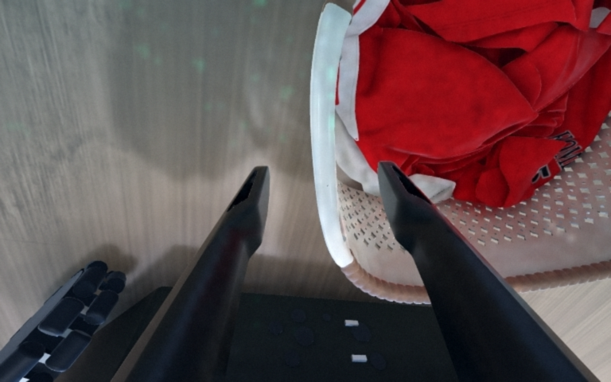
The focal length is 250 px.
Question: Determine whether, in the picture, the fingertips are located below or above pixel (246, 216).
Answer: In the picture, the fingertips are above pixel (246, 216).

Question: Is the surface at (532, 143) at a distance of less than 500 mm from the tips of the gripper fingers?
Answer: Yes.

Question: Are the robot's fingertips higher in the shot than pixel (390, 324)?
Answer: Yes.

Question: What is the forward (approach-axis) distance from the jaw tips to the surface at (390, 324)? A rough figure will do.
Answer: About 0.05 m, forward only.

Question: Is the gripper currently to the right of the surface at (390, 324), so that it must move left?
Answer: No.

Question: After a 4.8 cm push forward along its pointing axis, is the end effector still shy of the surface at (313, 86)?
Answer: No.

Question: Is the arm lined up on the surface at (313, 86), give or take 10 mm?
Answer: No.

